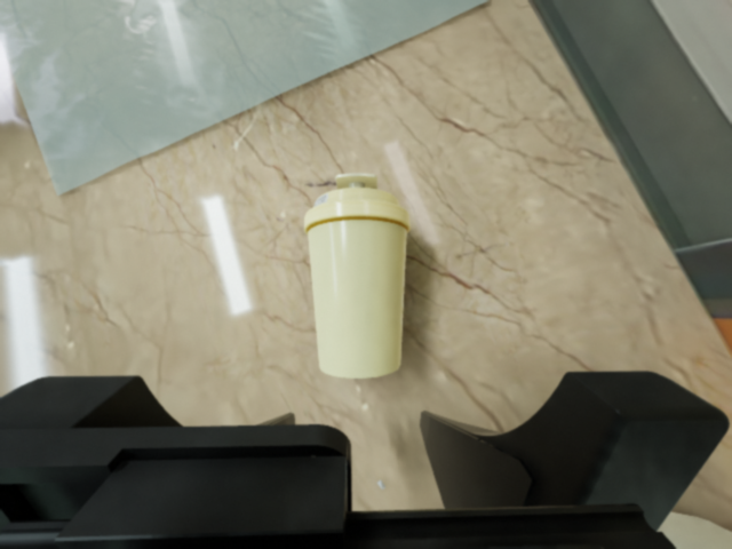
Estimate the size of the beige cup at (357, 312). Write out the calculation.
Physical span: about 11.1 cm
Edge pixels: (357, 219), (357, 378)
Apparent span = 378 - 219 = 159 px
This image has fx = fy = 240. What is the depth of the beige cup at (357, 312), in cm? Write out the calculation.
Depth = focal length * physical span / apparent span = 240 * 11.1 / 159 = 16.8 cm
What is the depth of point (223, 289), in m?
0.245
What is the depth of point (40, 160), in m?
0.268
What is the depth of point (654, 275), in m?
0.254
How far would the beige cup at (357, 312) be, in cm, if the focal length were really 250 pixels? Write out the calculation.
Depth = focal length * physical span / apparent span = 250 * 11.1 / 159 = 17.5 cm
